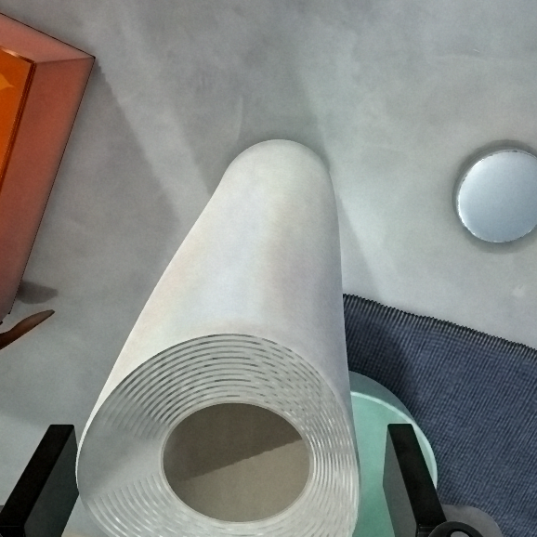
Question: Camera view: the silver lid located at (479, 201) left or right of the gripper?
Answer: Looks like right.

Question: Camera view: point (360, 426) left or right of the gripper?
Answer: Looks like right.

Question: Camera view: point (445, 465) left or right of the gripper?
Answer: Looks like right.

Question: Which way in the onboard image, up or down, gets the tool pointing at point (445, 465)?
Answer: Camera frame says down.

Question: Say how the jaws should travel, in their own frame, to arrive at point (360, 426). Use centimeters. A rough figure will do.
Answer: Go 8 cm to the right, 18 cm down and 23 cm forward.

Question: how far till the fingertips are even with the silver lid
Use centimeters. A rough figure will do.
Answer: 23 cm from the fingertips.

